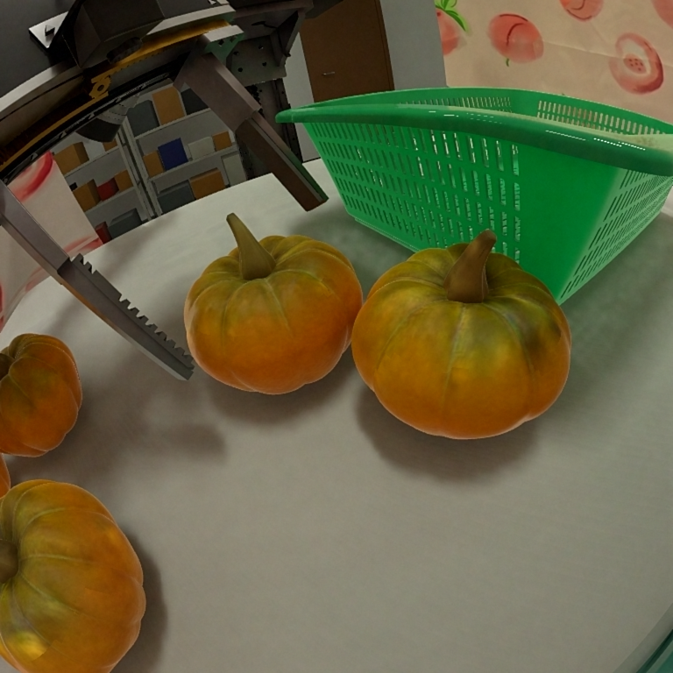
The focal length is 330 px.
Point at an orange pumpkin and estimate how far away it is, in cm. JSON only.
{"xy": [239, 337], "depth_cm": 11.2}
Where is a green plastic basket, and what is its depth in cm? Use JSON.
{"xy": [597, 202], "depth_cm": 8.4}
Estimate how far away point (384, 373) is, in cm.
9.6
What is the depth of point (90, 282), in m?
0.08
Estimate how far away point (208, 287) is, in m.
0.12
